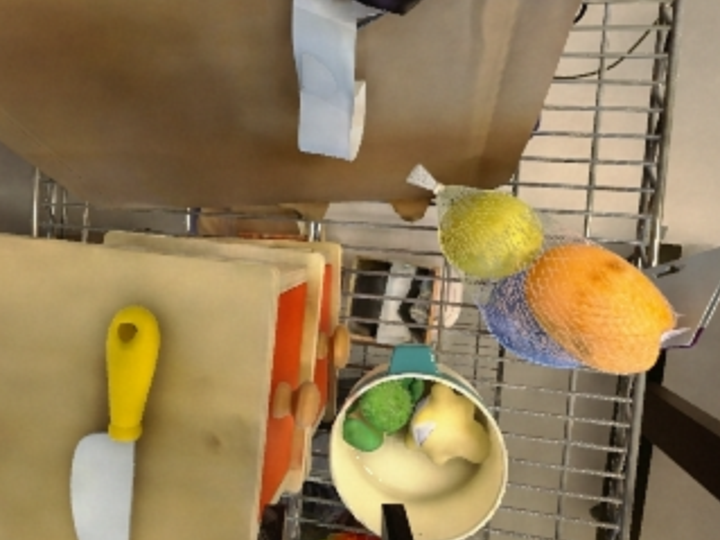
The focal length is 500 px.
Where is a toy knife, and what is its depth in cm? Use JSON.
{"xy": [138, 358], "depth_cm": 20.3}
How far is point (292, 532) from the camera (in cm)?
44.0
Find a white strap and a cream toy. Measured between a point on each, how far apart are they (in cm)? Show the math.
White strap: at (341, 105), depth: about 23.2 cm
Cream toy: at (441, 434), depth: about 37.9 cm
Offset across the image: about 22.5 cm
Depth offset = 37.9 - 23.2 = 14.7 cm
Distance = sqrt(offset across the image^2 + depth offset^2) = sqrt(22.5^2 + 14.7^2) = 26.9 cm
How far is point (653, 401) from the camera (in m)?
0.86
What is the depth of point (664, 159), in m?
0.37
